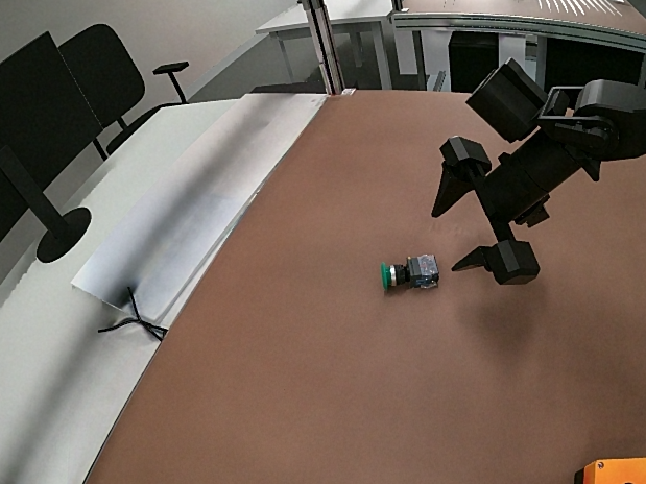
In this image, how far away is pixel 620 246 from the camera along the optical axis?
0.490 m

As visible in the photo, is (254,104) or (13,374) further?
(254,104)

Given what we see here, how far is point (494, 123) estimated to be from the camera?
0.341 meters

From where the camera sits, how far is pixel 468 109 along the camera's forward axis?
82.7 cm

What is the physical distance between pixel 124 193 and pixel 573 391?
3.483 feet

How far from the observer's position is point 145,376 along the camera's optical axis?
21.11 inches

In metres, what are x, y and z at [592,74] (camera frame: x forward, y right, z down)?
(1.416, 1.250, -0.802)

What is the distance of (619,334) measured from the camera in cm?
40.4

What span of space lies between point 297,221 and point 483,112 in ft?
1.349

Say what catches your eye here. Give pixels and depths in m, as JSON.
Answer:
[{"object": "green button", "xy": [414, 272], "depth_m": 0.517}]

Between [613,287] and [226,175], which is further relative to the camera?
[226,175]

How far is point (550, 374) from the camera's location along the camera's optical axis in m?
0.401

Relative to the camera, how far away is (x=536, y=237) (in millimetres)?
544

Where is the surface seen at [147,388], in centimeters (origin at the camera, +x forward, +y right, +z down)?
(52.0, -26.5, 21.8)

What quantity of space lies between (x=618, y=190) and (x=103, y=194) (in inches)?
48.57

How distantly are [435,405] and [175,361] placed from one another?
0.377m

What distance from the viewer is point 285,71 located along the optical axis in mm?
1979

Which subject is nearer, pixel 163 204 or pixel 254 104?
pixel 163 204
